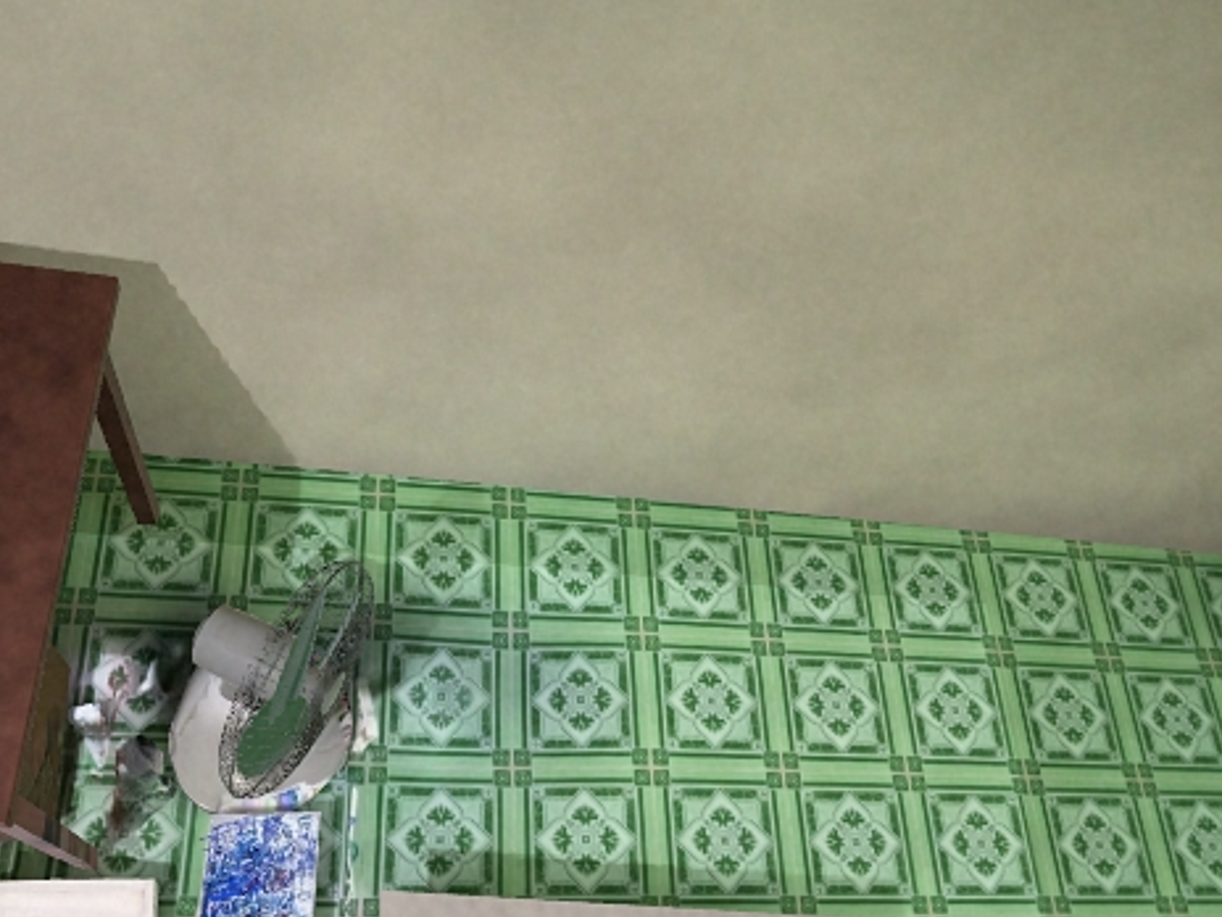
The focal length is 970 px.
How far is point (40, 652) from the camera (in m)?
1.225
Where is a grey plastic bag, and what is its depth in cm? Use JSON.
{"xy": [143, 773], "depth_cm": 182.1}
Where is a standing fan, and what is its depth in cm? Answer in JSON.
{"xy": [280, 702], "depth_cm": 148.5}
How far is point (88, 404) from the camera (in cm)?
136.3
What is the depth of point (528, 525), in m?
2.228
